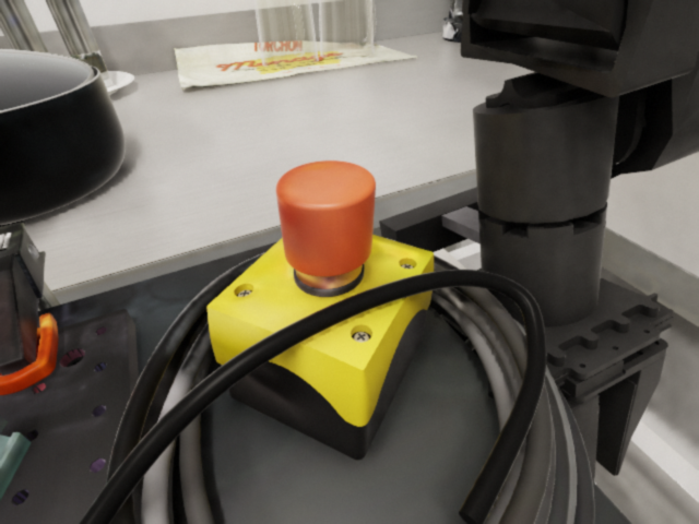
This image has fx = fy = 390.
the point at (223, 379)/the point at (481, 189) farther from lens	the point at (481, 189)
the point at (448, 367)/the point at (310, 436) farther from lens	the point at (448, 367)
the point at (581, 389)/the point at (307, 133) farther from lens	the point at (307, 133)
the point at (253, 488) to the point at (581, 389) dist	14.7 centimetres
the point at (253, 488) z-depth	15.3 centimetres
